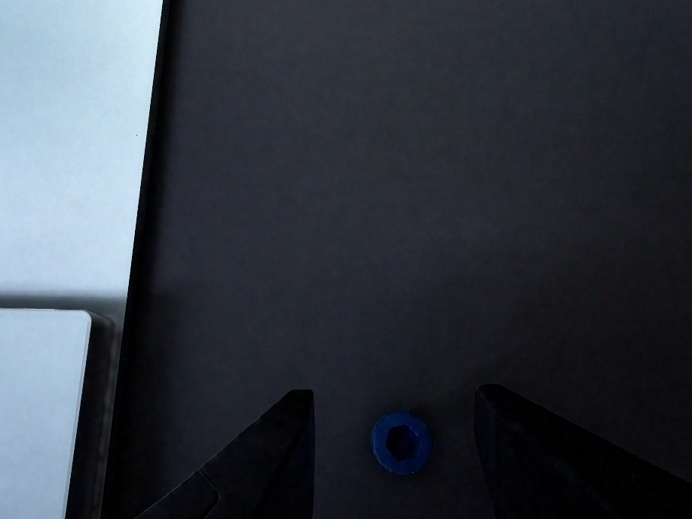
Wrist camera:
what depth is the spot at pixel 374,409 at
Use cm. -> 15.0
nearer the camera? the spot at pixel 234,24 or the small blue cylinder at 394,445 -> small blue cylinder at 394,445
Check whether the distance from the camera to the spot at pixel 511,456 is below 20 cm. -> Yes
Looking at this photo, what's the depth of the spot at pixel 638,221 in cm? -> 16.4
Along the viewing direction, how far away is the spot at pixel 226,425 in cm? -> 14.9
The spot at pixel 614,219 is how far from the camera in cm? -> 16.4
